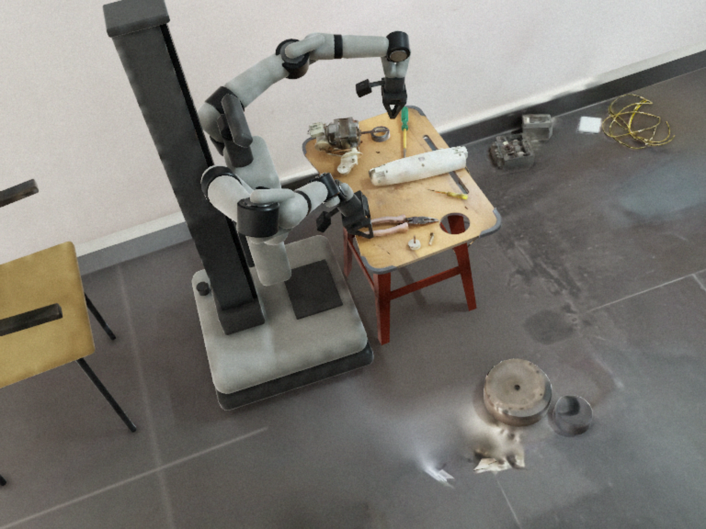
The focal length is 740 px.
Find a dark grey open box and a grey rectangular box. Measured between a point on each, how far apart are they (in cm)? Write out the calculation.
Dark grey open box: pixel (519, 154), depth ≈ 282.7 cm
Grey rectangular box: pixel (543, 124), depth ≈ 288.6 cm
Offset in the image plane ≈ 16.5 cm
Depth offset = 288.6 − 282.7 = 5.9 cm
Straight-line distance = √(offset in the image plane² + depth offset²) = √(16.5² + 5.9²) = 17.5 cm
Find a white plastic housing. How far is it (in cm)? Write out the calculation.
Position in the image: (424, 164)
Edge pixels: (370, 179), (467, 154)
Size in the image = √((467 − 370)² + (179 − 154)²) = 100 px
True size ≈ 28.4 cm
Distance from the camera = focal length × true size ÷ size in the image = 740 × 28.4 ÷ 100 = 210.2 cm
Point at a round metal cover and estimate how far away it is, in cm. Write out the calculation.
Position in the image: (509, 403)
Edge pixels: (483, 393), (552, 393)
Size in the image = 552 − 483 = 69 px
True size ≈ 19.7 cm
Distance from the camera = focal length × true size ÷ size in the image = 740 × 19.7 ÷ 69 = 211.3 cm
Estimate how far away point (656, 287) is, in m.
2.42
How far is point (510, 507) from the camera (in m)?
2.00
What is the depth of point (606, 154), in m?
2.84
